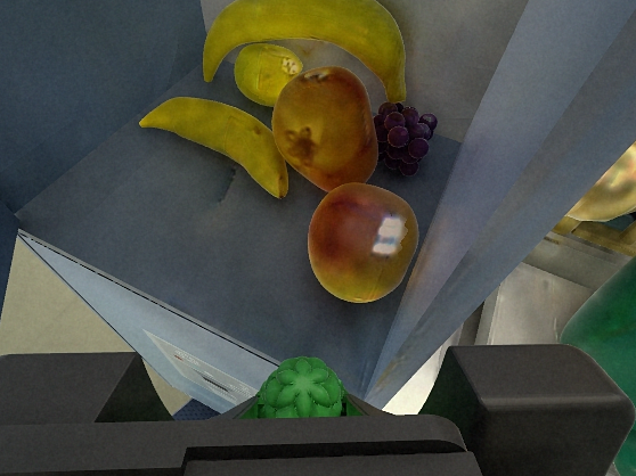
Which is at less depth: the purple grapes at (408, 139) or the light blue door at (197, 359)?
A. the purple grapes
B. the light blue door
A

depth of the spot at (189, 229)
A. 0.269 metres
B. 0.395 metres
A

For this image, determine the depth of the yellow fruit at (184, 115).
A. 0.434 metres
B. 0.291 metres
B

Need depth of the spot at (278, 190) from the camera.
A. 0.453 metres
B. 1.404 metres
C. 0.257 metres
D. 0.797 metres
C

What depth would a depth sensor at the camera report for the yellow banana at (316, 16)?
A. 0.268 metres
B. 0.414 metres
A

